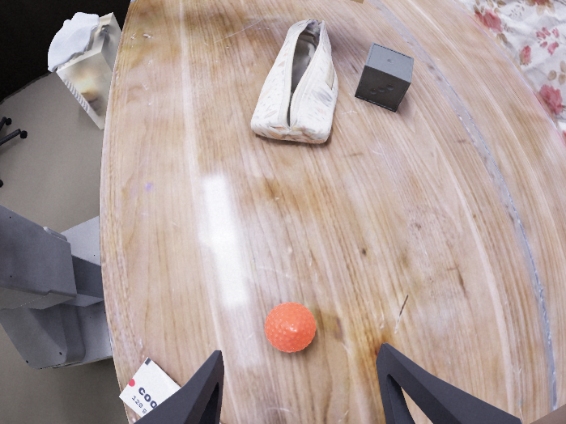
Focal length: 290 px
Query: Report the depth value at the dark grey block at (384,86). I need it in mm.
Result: 294 millimetres
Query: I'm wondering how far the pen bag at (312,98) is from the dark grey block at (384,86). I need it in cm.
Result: 8.6 centimetres
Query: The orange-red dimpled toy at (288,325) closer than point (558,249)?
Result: yes
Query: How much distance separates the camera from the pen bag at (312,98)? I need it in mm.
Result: 289 millimetres
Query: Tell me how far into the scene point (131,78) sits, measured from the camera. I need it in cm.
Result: 33.5 centimetres
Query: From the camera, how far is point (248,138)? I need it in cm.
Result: 29.7 centimetres
